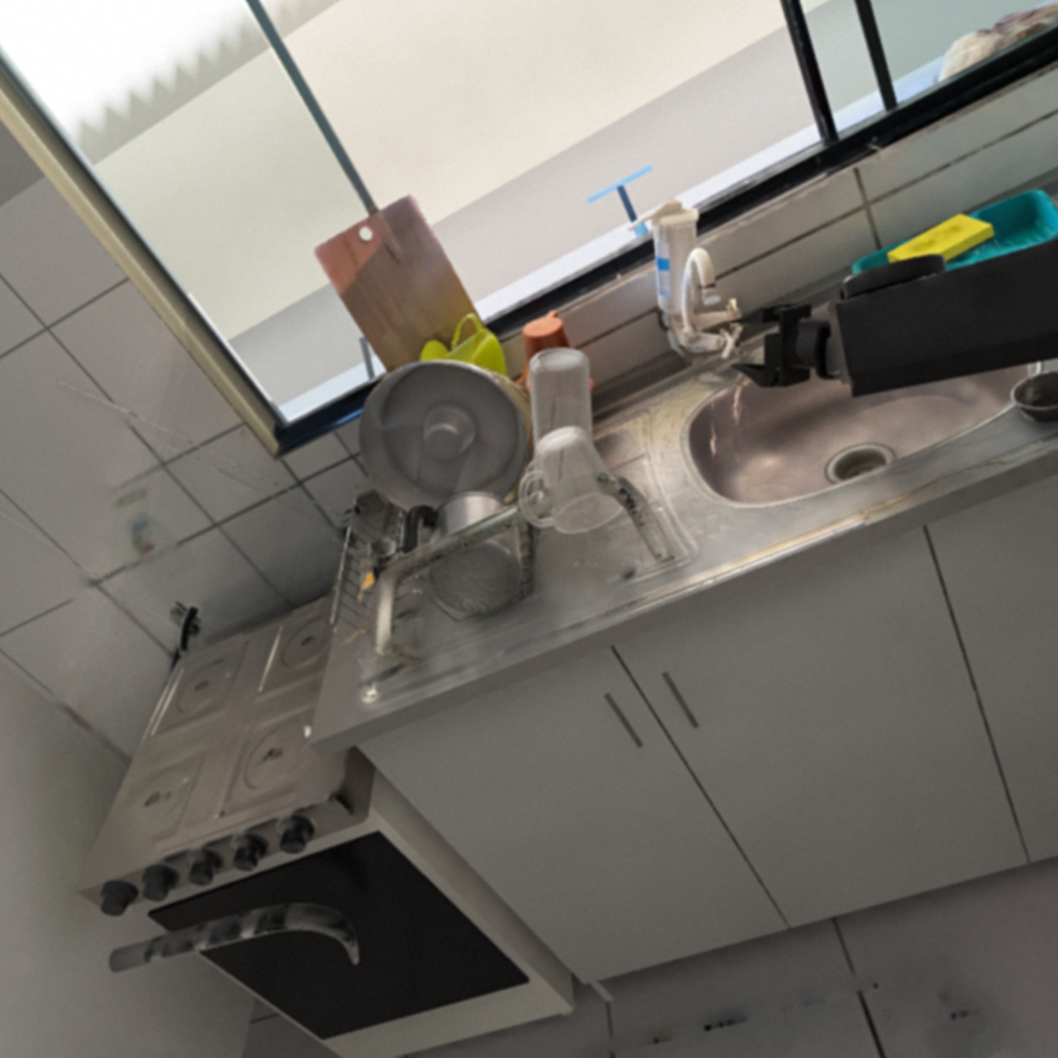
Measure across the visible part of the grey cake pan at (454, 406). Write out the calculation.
Actual size ~ 23.6 cm
Opposite edges: (359, 444), (523, 421)
Size in the image = sqrt((523 - 359)**2 + (444 - 421)**2) = 166 px
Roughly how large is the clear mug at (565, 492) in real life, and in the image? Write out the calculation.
Actual size ~ 11.4 cm
Opposite edges: (540, 441), (584, 530)
Size in the image = sqrt((584 - 540)**2 + (530 - 441)**2) = 99 px
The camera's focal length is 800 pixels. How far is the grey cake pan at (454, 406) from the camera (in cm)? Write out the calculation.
Depth = focal length * actual size / size in the image = 800 * 23.6 / 166 = 113.7 cm
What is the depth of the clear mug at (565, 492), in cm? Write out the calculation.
Depth = focal length * actual size / size in the image = 800 * 11.4 / 99 = 92.1 cm
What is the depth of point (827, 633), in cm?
98.1
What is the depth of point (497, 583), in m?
1.021
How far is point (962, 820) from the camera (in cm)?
118.2
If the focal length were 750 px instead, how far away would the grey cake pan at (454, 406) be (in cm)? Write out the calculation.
Depth = focal length * actual size / size in the image = 750 * 23.6 / 166 = 106.6 cm
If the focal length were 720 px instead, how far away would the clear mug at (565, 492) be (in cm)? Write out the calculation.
Depth = focal length * actual size / size in the image = 720 * 11.4 / 99 = 82.9 cm
